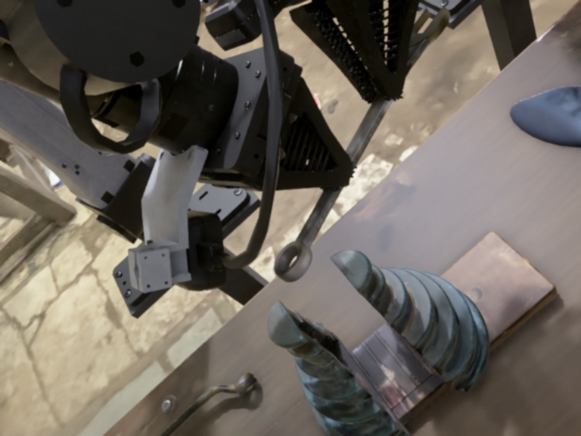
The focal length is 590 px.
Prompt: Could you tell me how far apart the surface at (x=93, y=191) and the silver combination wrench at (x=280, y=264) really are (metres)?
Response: Approximately 0.285 meters.

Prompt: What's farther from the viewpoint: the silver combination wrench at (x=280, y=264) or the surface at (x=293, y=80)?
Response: The silver combination wrench at (x=280, y=264).

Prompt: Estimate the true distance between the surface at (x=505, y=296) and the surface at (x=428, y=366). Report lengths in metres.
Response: Approximately 0.089 meters.

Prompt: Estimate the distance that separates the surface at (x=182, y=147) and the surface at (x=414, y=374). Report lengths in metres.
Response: Approximately 0.312 meters.

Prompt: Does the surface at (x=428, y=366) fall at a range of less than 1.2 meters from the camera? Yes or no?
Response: Yes.

